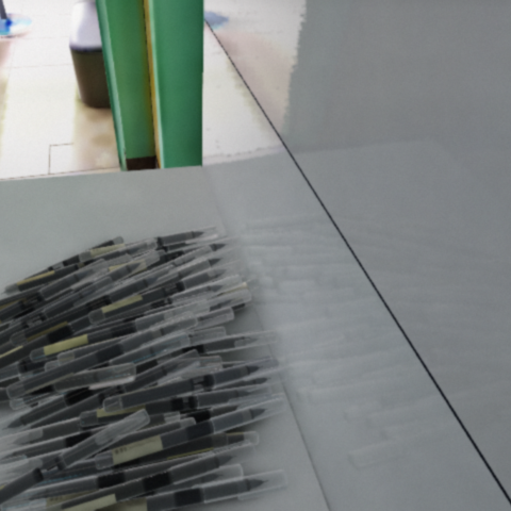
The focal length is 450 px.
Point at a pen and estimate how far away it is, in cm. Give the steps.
Location: (56, 322)
Edge pixels: (10, 342), (110, 298)
Size in the image = sqrt((110 - 10)**2 + (342 - 298)**2) = 109 px
Real size ~ 8.1 cm
Depth = focal length * real size / size in the image = 450 * 8.1 / 109 = 33.4 cm
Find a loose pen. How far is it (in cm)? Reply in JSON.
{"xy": [152, 480], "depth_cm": 29.3}
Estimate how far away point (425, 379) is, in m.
0.180
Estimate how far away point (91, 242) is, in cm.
47.6
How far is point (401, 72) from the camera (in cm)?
16.8
